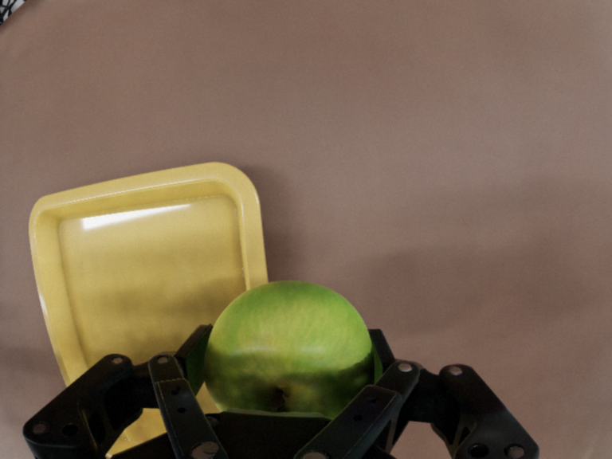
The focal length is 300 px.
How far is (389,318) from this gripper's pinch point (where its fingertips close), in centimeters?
13.5

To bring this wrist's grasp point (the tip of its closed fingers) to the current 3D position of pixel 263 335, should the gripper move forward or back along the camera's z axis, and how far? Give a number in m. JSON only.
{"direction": "back", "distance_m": 0.046}

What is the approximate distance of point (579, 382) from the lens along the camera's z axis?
26.3cm

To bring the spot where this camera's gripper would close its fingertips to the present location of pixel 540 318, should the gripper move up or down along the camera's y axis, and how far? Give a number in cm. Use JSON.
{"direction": "down", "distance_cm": 4.0}

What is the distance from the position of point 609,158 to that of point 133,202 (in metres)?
0.549

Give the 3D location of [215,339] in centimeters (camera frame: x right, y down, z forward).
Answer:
(-3.8, 4.6, 11.7)

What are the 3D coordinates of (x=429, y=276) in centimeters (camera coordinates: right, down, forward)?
(11.2, 4.2, 25.5)

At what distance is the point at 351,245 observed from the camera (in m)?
0.254

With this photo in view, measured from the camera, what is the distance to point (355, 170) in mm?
249

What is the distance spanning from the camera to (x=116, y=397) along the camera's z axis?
0.090 meters

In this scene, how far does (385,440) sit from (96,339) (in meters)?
0.325

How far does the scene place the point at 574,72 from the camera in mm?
232

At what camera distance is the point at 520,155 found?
24.4 centimetres

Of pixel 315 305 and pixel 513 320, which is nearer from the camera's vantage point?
pixel 315 305

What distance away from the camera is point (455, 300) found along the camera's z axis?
0.256 m

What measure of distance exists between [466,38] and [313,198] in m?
0.232

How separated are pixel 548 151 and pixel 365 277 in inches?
9.60

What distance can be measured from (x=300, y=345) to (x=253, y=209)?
13.3 centimetres

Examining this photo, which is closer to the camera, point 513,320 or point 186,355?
point 186,355

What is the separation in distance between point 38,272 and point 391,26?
0.439 metres

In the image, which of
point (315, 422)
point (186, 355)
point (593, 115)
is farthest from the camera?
point (593, 115)

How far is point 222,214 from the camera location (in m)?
0.249

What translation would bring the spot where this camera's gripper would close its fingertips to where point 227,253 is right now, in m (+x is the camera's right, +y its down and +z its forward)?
(-0.060, -0.039, 0.098)

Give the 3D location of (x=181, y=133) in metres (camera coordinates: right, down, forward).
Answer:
(-0.113, -0.087, 0.249)

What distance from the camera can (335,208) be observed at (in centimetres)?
25.2

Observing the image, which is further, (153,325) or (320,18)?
(153,325)

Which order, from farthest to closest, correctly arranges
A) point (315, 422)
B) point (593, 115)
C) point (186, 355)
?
1. point (593, 115)
2. point (186, 355)
3. point (315, 422)
